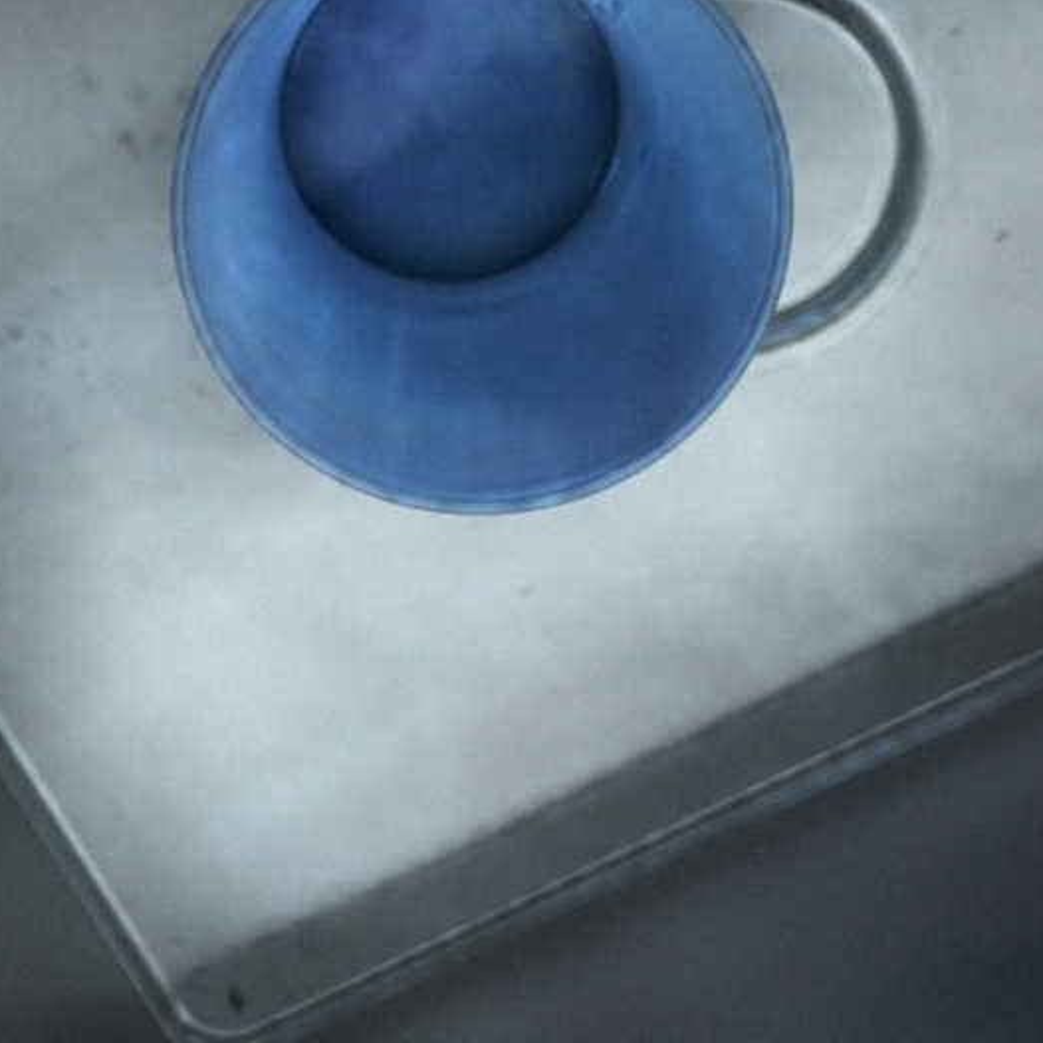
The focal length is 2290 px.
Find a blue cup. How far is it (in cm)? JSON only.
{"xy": [395, 223], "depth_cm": 24.1}
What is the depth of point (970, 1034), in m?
0.216
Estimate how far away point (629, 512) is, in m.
0.253
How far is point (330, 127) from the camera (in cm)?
23.8
